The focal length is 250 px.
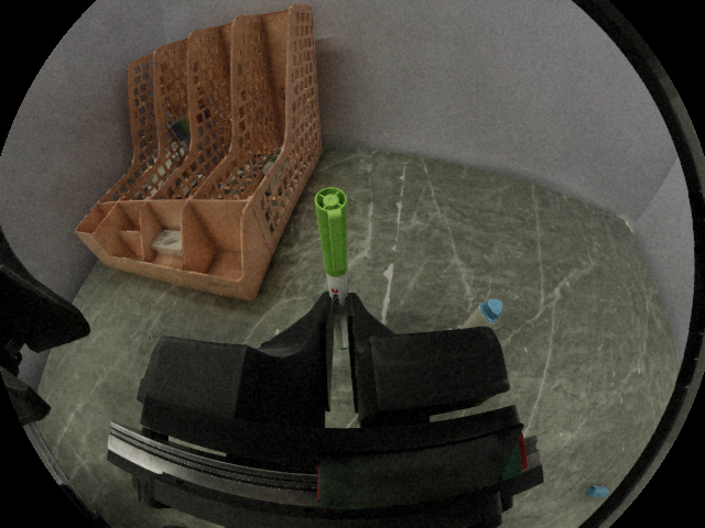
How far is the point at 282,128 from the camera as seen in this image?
0.413 metres

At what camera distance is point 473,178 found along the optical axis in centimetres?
40.6

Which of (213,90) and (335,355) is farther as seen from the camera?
(213,90)

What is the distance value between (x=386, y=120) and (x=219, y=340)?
42.8 cm

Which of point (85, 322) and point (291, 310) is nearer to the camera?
point (85, 322)

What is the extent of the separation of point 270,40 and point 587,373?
64.1cm

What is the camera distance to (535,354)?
21.4 centimetres

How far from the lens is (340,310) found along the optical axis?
0.143 meters

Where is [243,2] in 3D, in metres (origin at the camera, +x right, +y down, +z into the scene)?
(-0.195, -0.470, 0.249)

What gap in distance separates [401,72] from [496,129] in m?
0.193

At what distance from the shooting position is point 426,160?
438mm

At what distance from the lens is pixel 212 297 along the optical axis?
0.262 m

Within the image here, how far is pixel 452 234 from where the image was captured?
31.9 centimetres

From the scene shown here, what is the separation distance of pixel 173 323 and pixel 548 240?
0.534 meters

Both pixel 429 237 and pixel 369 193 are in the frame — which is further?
pixel 369 193

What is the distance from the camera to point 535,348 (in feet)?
0.717

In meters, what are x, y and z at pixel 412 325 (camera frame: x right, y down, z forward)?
(0.060, 0.061, 0.244)

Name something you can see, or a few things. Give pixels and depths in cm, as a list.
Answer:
- orange divided rack [230, 227]: 26.1 cm
- green pen cap [335, 235]: 9.3 cm
